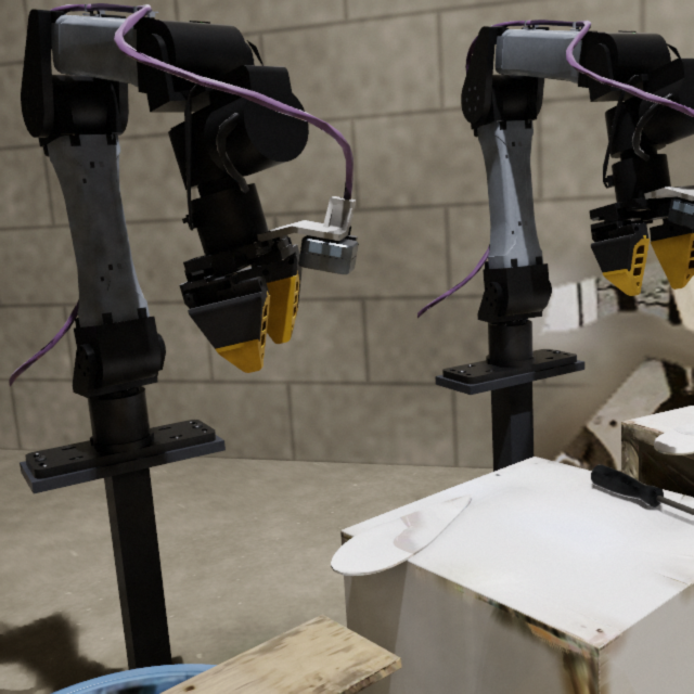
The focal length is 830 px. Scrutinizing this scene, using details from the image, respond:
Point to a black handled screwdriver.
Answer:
[612, 482]

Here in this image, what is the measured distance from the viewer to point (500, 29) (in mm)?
1054

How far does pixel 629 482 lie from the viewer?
2.857 ft

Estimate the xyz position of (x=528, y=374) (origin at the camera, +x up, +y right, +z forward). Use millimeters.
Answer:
(-39, 254, 1162)

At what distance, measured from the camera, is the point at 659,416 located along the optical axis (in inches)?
46.64

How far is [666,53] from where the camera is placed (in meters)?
0.881

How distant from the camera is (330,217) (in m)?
0.685

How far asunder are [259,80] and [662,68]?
447 mm

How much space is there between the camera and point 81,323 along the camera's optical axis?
0.882 m

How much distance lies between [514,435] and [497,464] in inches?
2.41

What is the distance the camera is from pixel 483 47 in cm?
107.4

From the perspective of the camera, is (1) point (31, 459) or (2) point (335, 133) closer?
(2) point (335, 133)

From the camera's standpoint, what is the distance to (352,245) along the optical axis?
662 millimetres

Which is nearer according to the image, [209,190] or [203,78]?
[203,78]

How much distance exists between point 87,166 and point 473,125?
0.543 m

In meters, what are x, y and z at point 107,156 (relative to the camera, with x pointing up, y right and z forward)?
(0.197, -0.248, 0.862)

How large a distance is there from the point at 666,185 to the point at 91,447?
26.79 inches

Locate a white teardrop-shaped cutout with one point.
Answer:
[371, 556]
